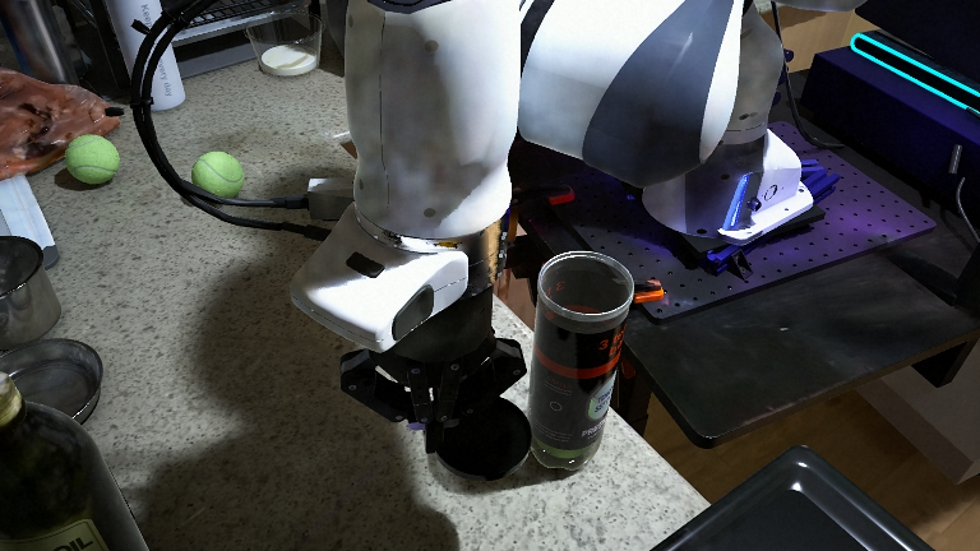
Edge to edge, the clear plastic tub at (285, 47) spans 11.3 cm.
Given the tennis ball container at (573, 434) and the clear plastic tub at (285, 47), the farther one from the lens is the clear plastic tub.
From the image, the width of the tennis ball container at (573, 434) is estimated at 7.1 cm.
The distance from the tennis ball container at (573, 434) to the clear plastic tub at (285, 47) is 86.9 cm.
